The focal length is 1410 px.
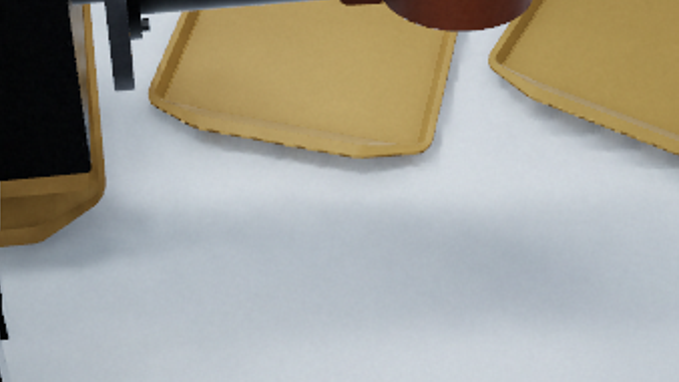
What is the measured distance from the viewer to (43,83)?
3.342 feet

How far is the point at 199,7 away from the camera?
1034 millimetres

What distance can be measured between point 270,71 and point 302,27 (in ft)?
0.263

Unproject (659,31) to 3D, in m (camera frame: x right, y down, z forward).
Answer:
(0.368, -0.183, 1.622)

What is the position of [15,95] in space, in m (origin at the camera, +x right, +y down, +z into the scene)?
(-0.236, -0.069, 1.023)

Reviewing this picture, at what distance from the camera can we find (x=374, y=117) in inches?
59.77

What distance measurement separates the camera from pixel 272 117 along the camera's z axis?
4.963 feet

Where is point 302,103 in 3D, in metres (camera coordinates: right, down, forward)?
(-0.040, -0.095, 1.528)

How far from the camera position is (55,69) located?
1.010 m

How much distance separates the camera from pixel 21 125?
3.438 ft

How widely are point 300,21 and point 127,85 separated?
0.603 m

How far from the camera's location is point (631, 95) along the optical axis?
1553 mm

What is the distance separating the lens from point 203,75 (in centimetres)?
155.0

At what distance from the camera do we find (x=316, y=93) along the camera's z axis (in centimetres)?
153.8
